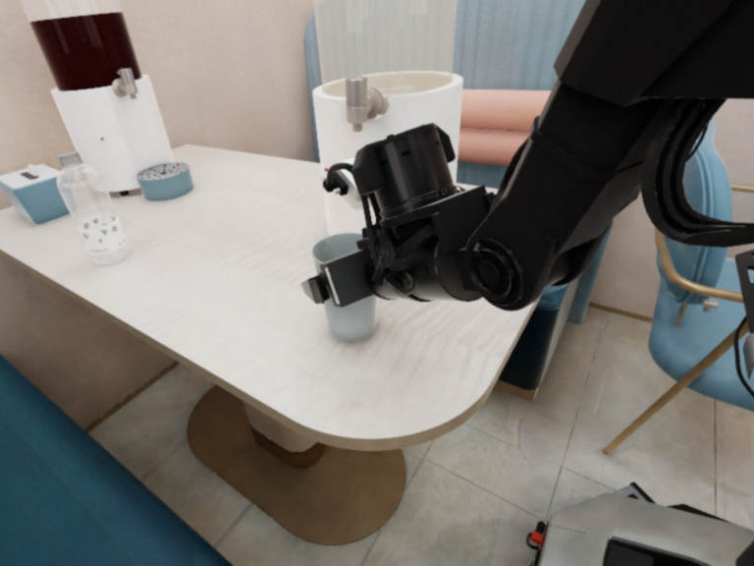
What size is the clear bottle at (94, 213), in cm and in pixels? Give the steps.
Physical span ≈ 16.3 cm
Opposite edges: (73, 167), (116, 262)
Apparent span = √((116 − 73)² + (262 − 167)²) = 104 px
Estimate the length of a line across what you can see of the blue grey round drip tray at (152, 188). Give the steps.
Physical span ≈ 11.4 cm
Opposite edges: (140, 187), (192, 179)
Apparent span = √((192 − 140)² + (187 − 179)²) = 53 px
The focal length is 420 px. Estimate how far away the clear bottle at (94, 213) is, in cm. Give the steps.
Depth = focal length × physical span ÷ apparent span = 420 × 16.3 ÷ 104 = 65.8 cm
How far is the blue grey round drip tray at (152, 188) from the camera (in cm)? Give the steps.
Depth = focal length × physical span ÷ apparent span = 420 × 11.4 ÷ 53 = 90.3 cm
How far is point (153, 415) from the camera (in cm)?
139.1
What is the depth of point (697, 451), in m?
1.110
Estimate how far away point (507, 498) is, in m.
1.057
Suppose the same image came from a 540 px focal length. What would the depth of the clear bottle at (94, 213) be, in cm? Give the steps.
Depth = focal length × physical span ÷ apparent span = 540 × 16.3 ÷ 104 = 84.6 cm
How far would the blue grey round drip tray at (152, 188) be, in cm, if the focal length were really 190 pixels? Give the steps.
Depth = focal length × physical span ÷ apparent span = 190 × 11.4 ÷ 53 = 40.9 cm
